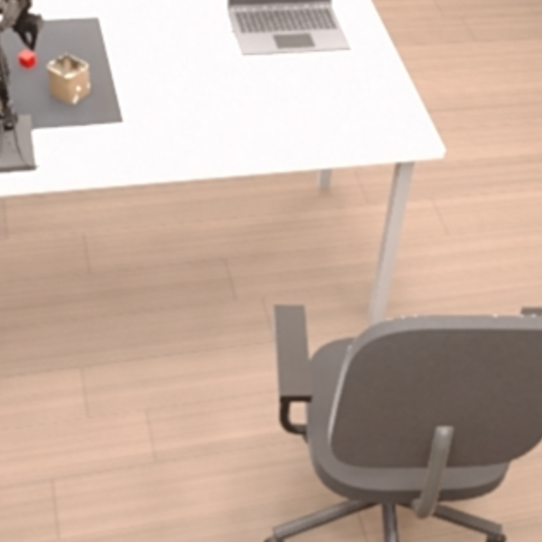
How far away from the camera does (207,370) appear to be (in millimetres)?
3175

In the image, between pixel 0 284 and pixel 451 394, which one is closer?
pixel 451 394

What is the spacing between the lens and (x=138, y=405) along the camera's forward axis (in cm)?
307.3

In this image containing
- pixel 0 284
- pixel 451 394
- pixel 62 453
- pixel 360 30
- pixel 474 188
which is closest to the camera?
pixel 451 394

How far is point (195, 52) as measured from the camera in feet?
9.91

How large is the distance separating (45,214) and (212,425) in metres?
1.01

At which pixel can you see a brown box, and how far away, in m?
(66,86), 2.784 m

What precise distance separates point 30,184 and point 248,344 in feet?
3.04

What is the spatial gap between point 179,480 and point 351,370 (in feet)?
3.62

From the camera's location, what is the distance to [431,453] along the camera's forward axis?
2.18 meters

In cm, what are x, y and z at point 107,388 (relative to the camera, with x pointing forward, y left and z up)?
(311.1, 46.4, -33.5)

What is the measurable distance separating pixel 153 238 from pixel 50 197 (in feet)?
1.28

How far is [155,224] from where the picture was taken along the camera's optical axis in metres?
3.60

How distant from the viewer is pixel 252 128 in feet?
9.19

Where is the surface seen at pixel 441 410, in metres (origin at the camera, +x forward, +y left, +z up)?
(2.078, -0.333, -0.273)

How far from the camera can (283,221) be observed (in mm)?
3655

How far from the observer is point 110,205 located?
365.6cm

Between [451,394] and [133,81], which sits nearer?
[451,394]
